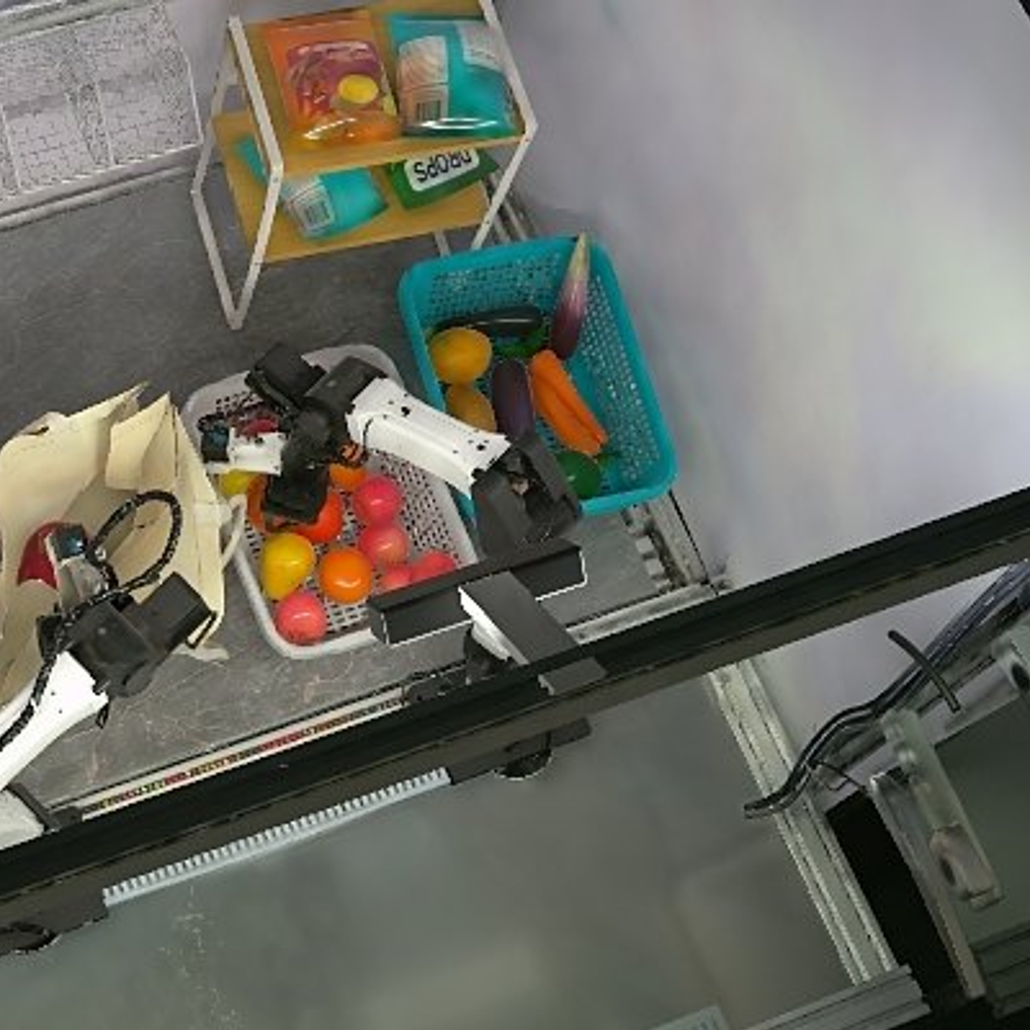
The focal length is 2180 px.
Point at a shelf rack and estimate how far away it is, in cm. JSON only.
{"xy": [266, 235], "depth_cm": 247.6}
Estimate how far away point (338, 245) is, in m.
2.55
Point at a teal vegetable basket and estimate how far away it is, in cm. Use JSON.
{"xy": [657, 480], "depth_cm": 257.4}
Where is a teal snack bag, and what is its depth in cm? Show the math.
Location: (467, 73)
Edges: (396, 81), (504, 68)
Apparent size = √((504 − 396)² + (81 − 68)²) = 109 px
True size ≈ 12.0 cm
Depth = focal length × true size ÷ apparent size = 2180 × 12.0 ÷ 109 = 240.0 cm
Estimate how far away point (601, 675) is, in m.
1.49
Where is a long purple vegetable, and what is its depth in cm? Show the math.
Location: (565, 338)
Edges: (560, 359), (586, 229)
Apparent size = √((586 − 560)² + (359 − 229)²) = 133 px
True size ≈ 16.0 cm
Depth = focal length × true size ÷ apparent size = 2180 × 16.0 ÷ 133 = 262.3 cm
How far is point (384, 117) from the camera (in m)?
2.39
